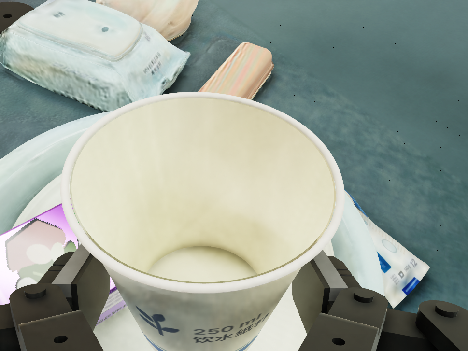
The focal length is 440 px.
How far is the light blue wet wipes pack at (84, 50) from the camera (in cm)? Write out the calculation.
Physical size ≈ 16.5 cm
Opposite edges: (17, 19), (167, 88)
Apparent size = √((167 - 17)² + (88 - 19)²) = 165 px
Depth = focal length × physical size / apparent size = 440 × 16.5 / 165 = 44.0 cm
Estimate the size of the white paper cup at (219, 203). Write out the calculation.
Physical size ≈ 7.2 cm
Opposite edges: (111, 277), (317, 137)
Apparent size = √((317 - 111)² + (277 - 137)²) = 249 px
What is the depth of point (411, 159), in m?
0.453
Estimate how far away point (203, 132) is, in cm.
14.9
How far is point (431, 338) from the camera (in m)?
0.101
